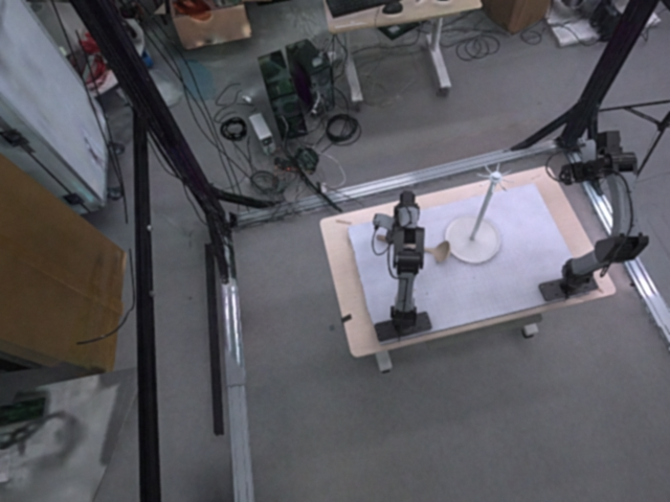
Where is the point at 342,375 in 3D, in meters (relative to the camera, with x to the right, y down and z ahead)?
(0.038, 0.606, 2.290)

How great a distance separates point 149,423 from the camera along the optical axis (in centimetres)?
127.4

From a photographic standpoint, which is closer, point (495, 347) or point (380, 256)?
point (380, 256)

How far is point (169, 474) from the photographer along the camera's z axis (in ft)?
7.08

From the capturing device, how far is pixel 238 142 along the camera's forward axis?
301.3cm

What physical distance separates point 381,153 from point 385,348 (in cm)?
151.1

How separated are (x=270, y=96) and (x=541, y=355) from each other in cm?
198.0

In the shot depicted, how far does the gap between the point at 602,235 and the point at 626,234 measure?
1.36m

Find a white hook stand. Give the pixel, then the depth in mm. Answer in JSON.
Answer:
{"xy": [466, 229], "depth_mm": 1859}

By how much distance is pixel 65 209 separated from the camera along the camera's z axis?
2.29 meters

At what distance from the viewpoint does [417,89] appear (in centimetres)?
308.6

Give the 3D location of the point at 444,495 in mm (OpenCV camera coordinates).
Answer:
(468, 1047, 2024)

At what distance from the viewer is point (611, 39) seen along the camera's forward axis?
217.6 centimetres

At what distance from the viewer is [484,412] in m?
2.16

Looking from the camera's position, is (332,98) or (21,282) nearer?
(21,282)

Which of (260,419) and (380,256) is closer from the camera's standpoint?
(380,256)

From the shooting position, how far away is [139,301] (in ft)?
4.74

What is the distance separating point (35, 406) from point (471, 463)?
2.00 m
